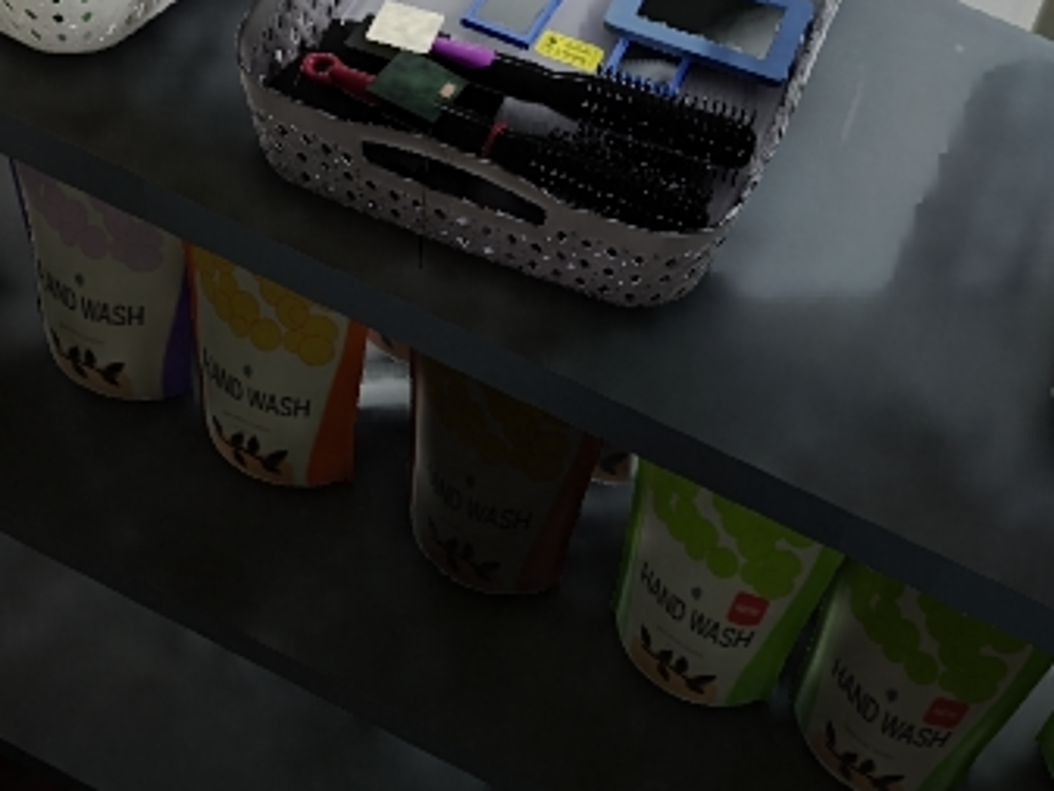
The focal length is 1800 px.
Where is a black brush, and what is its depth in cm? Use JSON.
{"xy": [717, 148], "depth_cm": 91.6}
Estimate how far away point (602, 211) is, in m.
0.882
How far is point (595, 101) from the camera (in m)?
0.919
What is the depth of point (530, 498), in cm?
111.4
